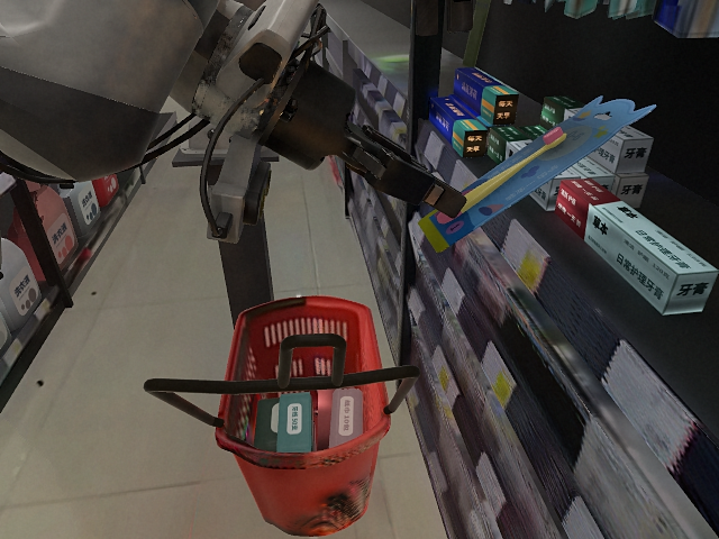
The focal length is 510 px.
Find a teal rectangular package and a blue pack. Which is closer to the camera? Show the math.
Teal rectangular package: pixel (294, 437), depth ≈ 105.7 cm
Blue pack: pixel (543, 156), depth ≈ 44.0 cm
Compare the depths: 44.0 < 105.7
Closer to the camera: blue pack
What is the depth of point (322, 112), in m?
0.37
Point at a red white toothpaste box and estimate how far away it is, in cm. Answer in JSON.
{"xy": [666, 276], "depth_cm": 46.6}
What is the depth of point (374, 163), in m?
0.37
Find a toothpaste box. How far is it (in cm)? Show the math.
Position in the image: (465, 81)
Opposite edges: (475, 112), (494, 79)
Span in the image = sqrt((494 - 475)^2 + (112 - 79)^2) = 38 px
Actual span ≈ 6.5 cm
Distance from the camera = focal length * actual span / span in the image = 510 * 6.5 / 38 = 87.2 cm
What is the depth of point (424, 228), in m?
0.47
